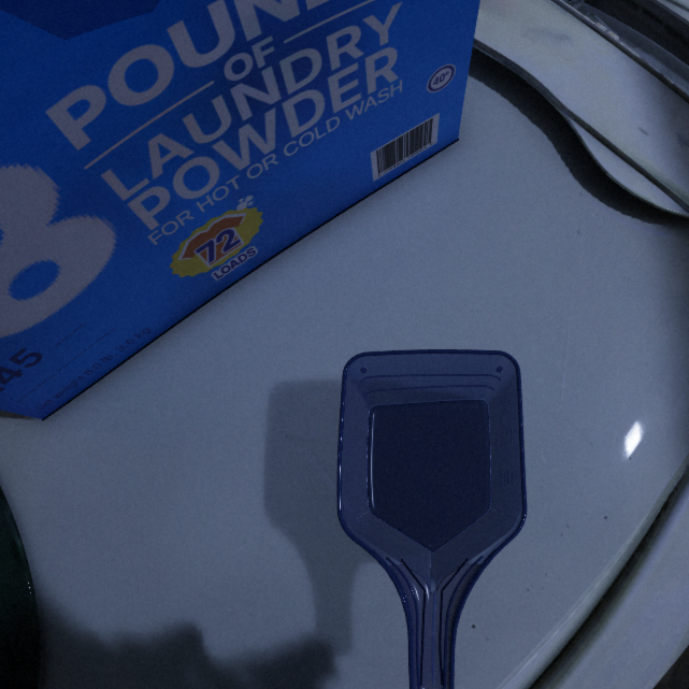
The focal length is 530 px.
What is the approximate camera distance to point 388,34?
0.173 meters

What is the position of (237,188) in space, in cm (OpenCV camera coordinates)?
(-4.5, -6.3, 20.7)

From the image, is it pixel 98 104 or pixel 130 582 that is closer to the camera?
pixel 98 104

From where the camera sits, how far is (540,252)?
0.259 metres

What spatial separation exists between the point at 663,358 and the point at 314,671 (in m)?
0.237

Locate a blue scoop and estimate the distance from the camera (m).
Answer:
(439,460), 0.238 m

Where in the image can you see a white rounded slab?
[598, 77]

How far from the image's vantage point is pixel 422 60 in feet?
0.650

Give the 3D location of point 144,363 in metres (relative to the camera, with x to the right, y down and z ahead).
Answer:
(-0.108, 0.009, 0.272)

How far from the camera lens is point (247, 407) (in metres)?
0.258

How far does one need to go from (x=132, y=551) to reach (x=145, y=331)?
114mm

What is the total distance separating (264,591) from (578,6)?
1.517ft

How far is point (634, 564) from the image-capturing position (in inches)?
9.09

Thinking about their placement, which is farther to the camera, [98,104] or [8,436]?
[8,436]

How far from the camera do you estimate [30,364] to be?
219 millimetres

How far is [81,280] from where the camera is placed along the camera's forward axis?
0.194m

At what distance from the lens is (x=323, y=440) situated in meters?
0.249

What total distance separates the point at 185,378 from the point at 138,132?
0.143 metres

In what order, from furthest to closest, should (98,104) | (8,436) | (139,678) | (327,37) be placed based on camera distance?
(8,436), (139,678), (327,37), (98,104)
